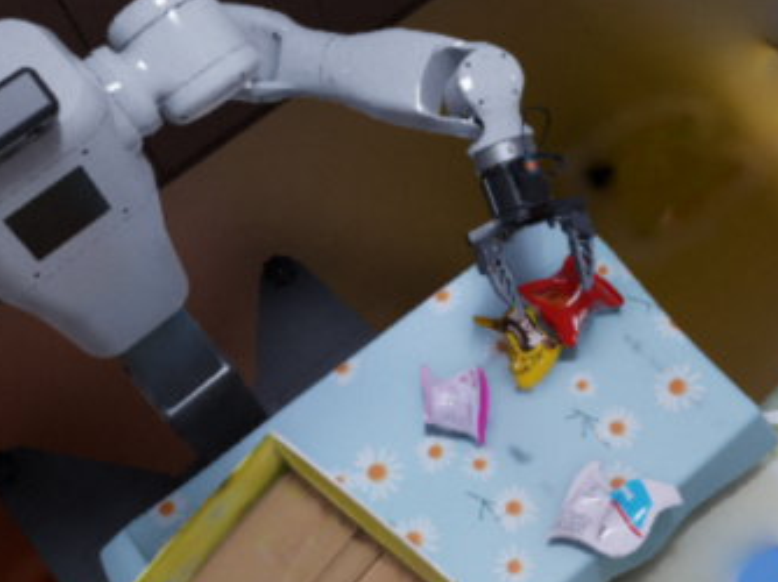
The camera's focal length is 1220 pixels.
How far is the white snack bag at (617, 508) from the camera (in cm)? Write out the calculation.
True span ≈ 9.2 cm
Edge pixels: (602, 554), (626, 482)
Span in the image = √((626 − 602)² + (554 − 482)²) = 76 px
Depth = focal length × true span / span in the image = 1220 × 9.2 / 76 = 147.7 cm
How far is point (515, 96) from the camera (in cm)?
139.5
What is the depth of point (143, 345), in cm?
150.4
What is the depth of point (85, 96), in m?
1.132
